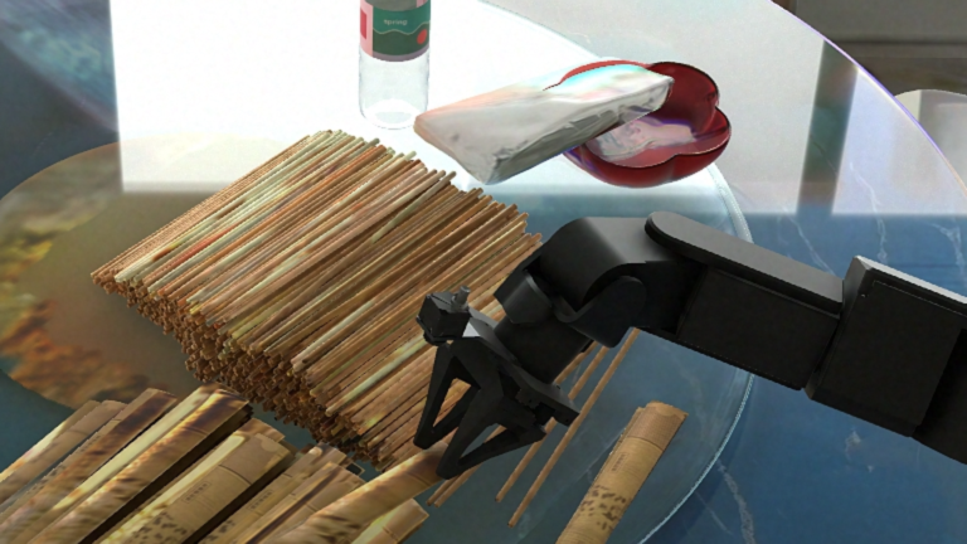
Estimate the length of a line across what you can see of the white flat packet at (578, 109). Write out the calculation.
Actual size ≈ 22.5 cm
Endpoints: (443, 153), (673, 79)
Size in pixels = √((673 - 443)² + (153 - 79)²) = 242 px
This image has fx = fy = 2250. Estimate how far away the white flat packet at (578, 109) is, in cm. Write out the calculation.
Depth = focal length × actual size / size in pixels = 2250 × 22.5 / 242 = 209.2 cm
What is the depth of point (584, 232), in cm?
158.0
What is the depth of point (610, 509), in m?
1.738
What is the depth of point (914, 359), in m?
1.583
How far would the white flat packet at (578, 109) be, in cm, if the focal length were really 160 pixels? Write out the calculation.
Depth = focal length × actual size / size in pixels = 160 × 22.5 / 242 = 14.9 cm
